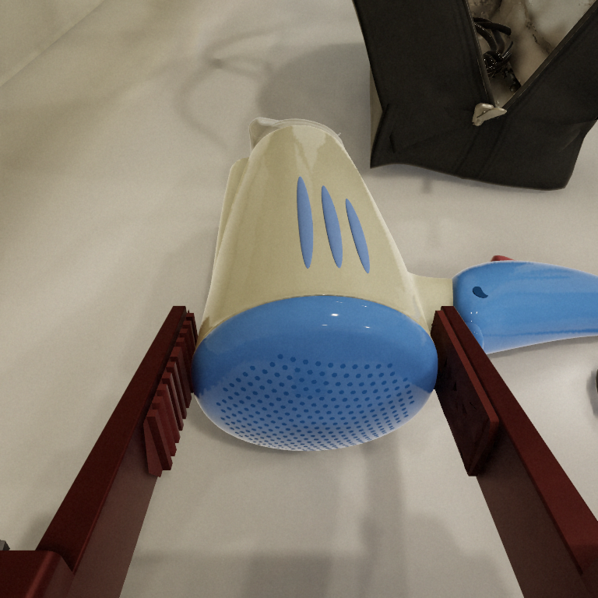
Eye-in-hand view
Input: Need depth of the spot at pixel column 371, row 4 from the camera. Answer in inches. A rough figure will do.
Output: 7
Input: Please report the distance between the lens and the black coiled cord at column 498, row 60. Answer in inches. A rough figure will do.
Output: 12
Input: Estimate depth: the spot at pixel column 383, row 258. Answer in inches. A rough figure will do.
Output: 5
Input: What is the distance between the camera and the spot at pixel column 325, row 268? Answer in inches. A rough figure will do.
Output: 4
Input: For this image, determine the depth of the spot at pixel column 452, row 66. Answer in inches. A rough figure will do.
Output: 8
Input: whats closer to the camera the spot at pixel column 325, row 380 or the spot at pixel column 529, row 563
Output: spot at pixel column 529, row 563
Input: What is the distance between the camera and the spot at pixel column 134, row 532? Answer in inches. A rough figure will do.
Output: 3
